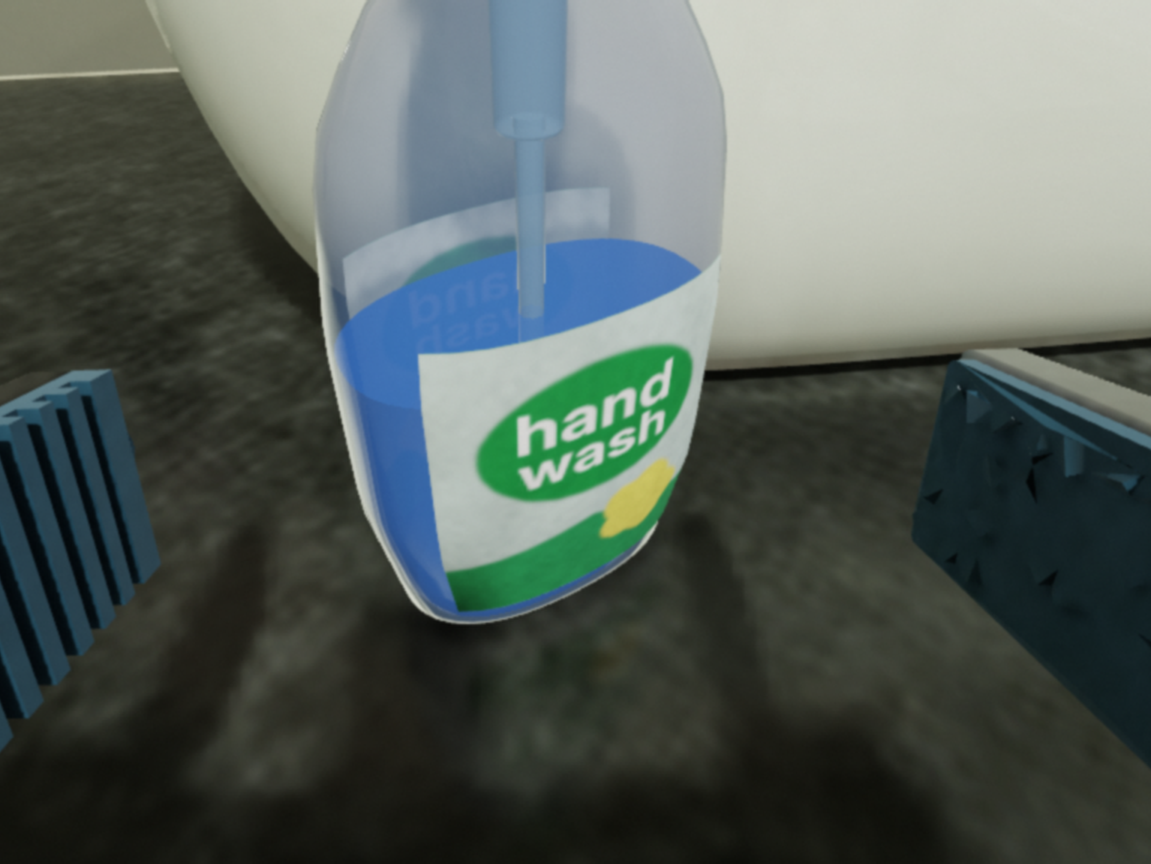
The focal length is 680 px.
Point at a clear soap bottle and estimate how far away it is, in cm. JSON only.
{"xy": [448, 200], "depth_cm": 7.8}
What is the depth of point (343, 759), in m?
0.121
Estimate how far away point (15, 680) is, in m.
0.057
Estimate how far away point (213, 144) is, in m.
0.350
